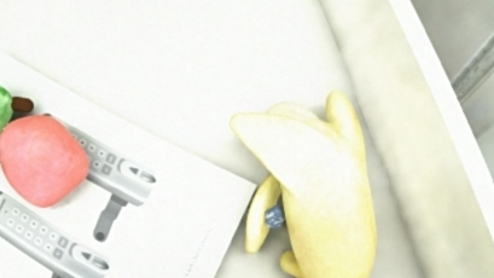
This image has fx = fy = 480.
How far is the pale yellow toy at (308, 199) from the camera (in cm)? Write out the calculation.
Actual size ≈ 6.9 cm
Endpoints: (250, 208), (370, 190)
Size in the image = √((370 - 250)² + (208 - 190)²) = 121 px
Depth = focal length × actual size / size in the image = 480 × 6.9 / 121 = 27.4 cm
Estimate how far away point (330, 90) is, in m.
0.344
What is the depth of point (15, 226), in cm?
24.9
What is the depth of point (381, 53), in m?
0.296
